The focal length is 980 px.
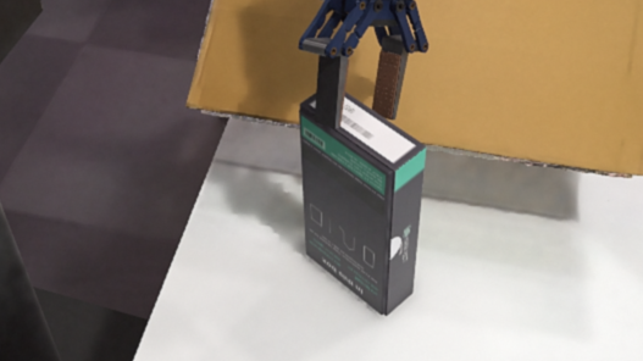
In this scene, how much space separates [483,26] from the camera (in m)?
0.910

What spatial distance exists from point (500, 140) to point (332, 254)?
18.4 cm

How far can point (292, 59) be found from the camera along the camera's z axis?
92.9cm

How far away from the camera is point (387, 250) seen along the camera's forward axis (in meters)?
0.827

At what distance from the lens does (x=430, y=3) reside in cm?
92.3

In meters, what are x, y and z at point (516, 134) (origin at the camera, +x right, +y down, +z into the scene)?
(0.175, -0.041, 0.878)

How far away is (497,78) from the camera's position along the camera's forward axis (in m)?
0.895

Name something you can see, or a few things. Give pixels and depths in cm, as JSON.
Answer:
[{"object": "dark box", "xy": [402, 262], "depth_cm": 85.7}]

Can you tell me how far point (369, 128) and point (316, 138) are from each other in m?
0.048

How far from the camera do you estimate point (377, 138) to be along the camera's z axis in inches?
30.44

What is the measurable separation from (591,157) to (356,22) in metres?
0.258

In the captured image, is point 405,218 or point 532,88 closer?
point 405,218

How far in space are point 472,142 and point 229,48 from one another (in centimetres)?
25.0

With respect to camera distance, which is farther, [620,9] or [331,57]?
[620,9]

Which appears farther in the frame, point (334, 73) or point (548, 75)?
point (548, 75)

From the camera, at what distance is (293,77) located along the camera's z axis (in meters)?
0.923

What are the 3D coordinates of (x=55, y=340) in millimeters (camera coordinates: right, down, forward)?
(-356, 214, 1314)

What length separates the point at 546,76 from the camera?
88.9cm
